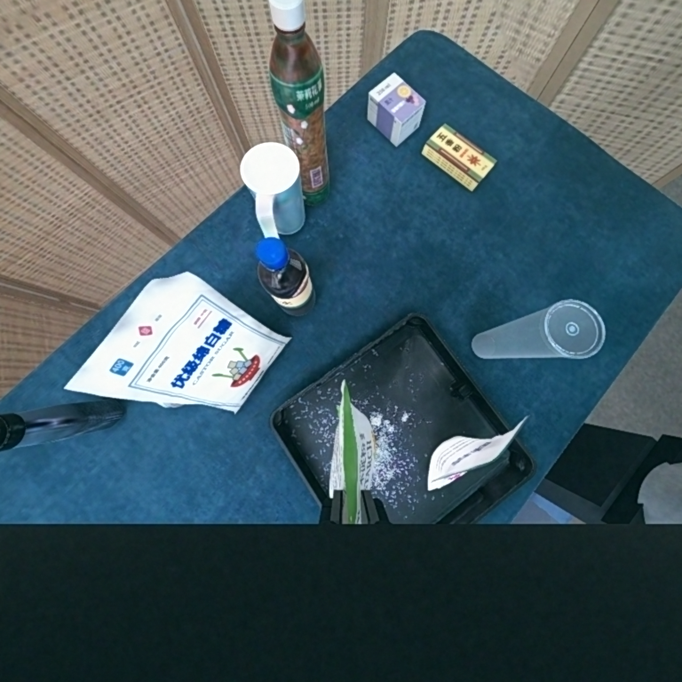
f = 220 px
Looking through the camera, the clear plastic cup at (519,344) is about twenty-six centimetres away.
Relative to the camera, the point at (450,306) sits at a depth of thirty-seven centimetres.
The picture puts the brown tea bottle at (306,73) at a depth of twenty-three centimetres.
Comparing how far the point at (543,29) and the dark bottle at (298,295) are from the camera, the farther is the point at (543,29).
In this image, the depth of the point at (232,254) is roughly thirty-eight centimetres.
